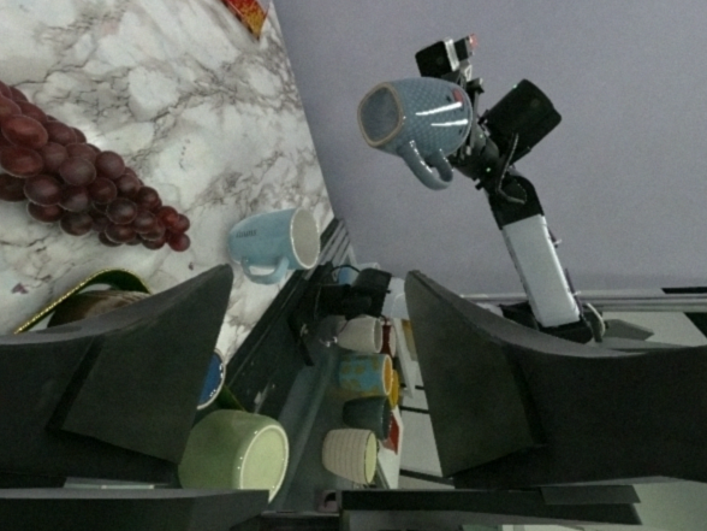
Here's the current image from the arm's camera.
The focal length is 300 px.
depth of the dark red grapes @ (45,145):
19.2 cm
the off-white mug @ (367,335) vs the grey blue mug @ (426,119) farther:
The off-white mug
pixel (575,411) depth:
5.7 cm
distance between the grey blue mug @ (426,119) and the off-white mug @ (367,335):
54.9 cm
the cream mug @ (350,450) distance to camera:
62.6 cm
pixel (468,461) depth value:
9.2 cm
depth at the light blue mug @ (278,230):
36.5 cm
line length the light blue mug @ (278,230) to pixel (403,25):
52.1 cm
